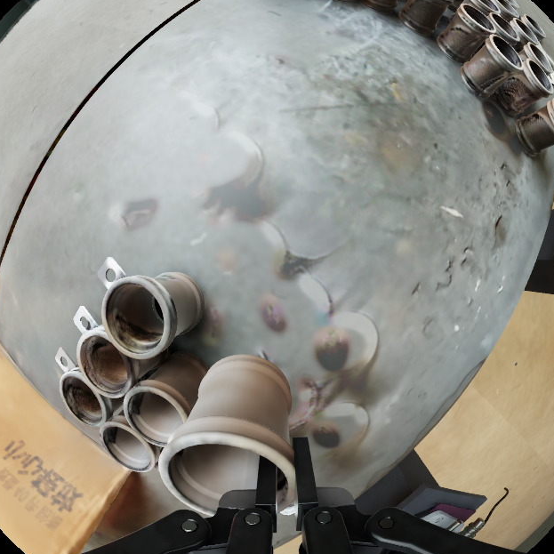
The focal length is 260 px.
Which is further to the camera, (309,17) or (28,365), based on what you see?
(28,365)

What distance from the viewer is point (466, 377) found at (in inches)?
9.20

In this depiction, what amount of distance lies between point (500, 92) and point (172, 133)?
440 millimetres

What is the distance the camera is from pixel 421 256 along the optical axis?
0.23m

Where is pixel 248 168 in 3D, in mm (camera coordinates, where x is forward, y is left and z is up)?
(223, 26, 100)

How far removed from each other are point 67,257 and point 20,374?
23.0 cm

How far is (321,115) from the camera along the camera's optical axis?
219 mm

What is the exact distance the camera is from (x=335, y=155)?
0.727 feet

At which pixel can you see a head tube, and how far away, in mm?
(489, 76), 171 mm

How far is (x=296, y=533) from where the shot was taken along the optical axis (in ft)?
0.81

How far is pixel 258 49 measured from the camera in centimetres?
21.4

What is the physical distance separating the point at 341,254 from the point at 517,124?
1.141ft

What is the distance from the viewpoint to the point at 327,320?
23.1 centimetres

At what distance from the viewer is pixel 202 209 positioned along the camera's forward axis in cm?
22.6

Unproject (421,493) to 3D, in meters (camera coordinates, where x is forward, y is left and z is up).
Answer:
(0.239, -0.210, -0.314)

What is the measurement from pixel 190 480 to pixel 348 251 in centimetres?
20.9

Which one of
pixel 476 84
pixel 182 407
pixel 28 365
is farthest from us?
pixel 28 365

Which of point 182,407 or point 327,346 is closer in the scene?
point 182,407
